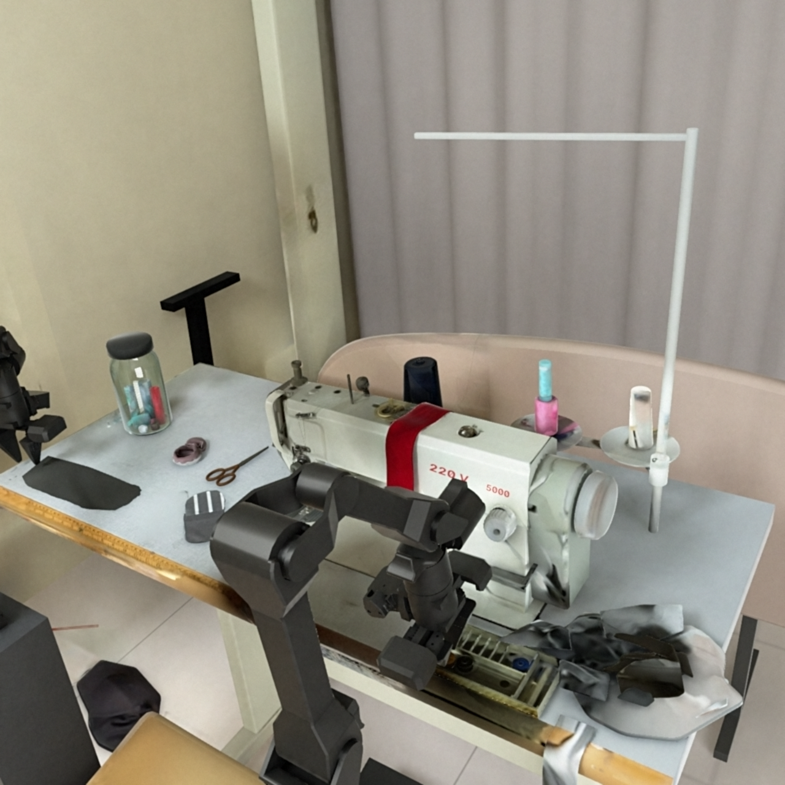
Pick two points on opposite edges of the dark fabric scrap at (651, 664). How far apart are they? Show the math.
True span ≈ 6.4 cm
Edges: (625, 666), (680, 662)
Span in pixels = √((680 − 625)² + (666 − 662)²) = 55 px
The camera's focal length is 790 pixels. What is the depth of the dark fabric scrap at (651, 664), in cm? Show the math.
Depth = focal length × true span / span in pixels = 790 × 6.4 / 55 = 91.9 cm
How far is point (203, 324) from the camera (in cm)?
269.9
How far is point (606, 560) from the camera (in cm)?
117.7
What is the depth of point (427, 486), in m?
1.099
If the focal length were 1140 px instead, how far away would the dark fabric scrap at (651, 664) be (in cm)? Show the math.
Depth = focal length × true span / span in pixels = 1140 × 6.4 / 55 = 132.7 cm
